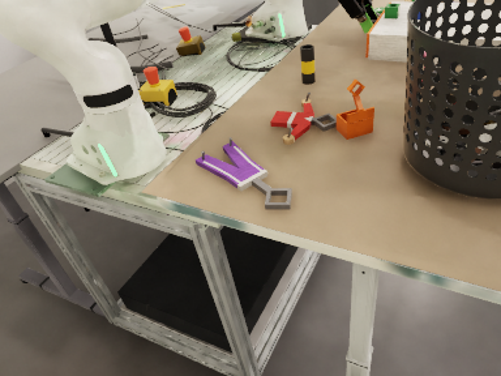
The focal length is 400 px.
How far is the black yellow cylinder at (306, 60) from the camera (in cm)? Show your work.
Actual span ≈ 7.4 cm
Edges: (306, 44), (308, 84)
Apparent span = √((308 − 306)² + (84 − 44)²) = 40 px
Distance = focal length × actual span ÷ apparent span = 400 × 7.4 ÷ 40 = 74.0 cm
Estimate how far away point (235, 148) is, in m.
0.616
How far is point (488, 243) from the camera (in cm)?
43.6
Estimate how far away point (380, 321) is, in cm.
135.5
